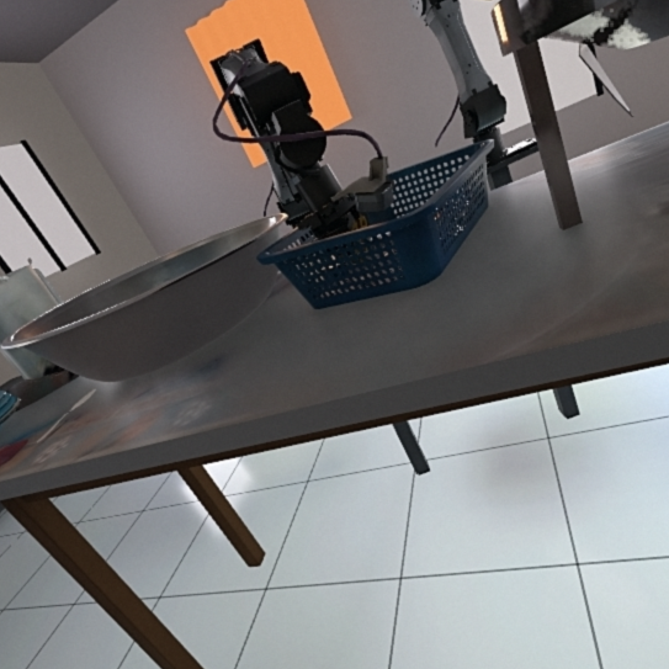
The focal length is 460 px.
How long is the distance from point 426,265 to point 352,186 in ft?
0.471

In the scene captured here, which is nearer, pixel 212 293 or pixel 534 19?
pixel 534 19

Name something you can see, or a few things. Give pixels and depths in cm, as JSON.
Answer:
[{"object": "blue basket", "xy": [429, 255], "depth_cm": 59.0}, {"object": "large steel bowl", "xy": [106, 348], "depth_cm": 69.8}]

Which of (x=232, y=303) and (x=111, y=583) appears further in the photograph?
(x=111, y=583)

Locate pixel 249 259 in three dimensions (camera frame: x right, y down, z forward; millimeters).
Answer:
(-136, -122, 752)

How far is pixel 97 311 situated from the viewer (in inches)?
40.65

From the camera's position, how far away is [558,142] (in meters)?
0.524

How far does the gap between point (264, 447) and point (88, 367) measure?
327mm

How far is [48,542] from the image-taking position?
0.885m

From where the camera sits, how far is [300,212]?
107.1cm

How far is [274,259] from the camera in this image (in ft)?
2.169

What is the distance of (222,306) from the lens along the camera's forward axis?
2.426 ft

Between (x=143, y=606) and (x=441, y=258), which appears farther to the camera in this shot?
(x=143, y=606)

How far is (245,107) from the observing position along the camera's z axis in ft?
1.992

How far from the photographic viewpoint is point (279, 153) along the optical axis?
56.0 centimetres

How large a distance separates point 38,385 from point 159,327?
0.536 m

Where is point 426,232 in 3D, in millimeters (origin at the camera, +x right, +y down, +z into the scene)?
(116, -128, 574)

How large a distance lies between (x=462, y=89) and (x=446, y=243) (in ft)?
1.831
